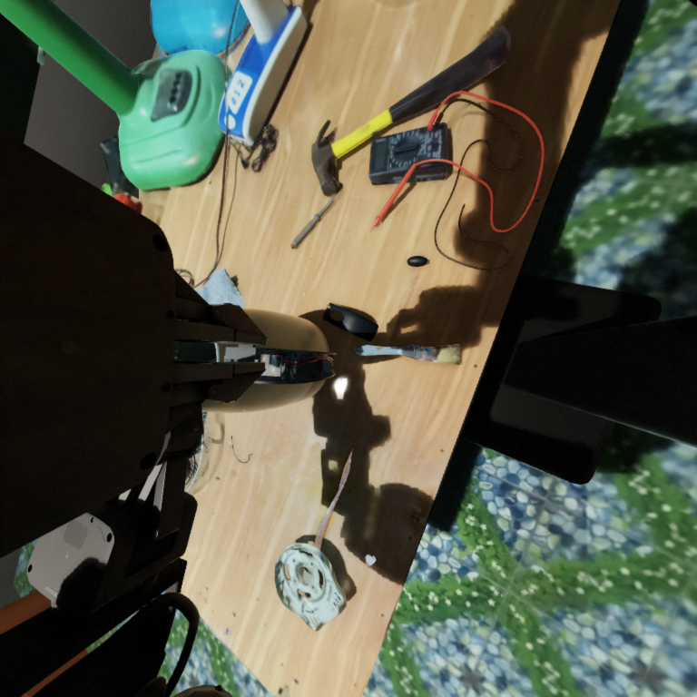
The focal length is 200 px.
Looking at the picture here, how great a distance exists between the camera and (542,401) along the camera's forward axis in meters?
0.611

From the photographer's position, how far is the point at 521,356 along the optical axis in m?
0.592

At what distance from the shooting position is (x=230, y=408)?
0.217 meters

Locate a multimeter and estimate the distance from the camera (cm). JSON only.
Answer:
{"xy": [418, 143], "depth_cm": 31.0}

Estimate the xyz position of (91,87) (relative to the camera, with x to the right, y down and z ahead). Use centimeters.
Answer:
(-53.9, -54.6, 42.8)

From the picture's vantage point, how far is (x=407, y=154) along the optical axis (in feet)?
1.028

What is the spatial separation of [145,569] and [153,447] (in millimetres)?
163

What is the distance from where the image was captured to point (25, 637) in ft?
0.396

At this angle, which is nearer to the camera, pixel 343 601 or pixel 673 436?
pixel 673 436

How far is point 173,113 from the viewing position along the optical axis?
46.7 cm

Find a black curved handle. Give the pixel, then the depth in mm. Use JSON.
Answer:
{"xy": [366, 325], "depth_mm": 327}

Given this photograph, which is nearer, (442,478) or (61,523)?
(61,523)

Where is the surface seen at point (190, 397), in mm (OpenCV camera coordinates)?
(-75, 23, 97)

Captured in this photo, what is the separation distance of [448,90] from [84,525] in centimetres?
62.1

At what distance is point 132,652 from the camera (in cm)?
16.0

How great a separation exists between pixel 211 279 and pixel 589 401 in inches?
29.46

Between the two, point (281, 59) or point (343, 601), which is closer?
point (343, 601)

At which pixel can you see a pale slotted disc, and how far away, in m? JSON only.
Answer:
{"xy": [308, 582], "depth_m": 0.347}

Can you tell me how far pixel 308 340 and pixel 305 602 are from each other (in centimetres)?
43.7

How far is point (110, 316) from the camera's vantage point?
0.053m
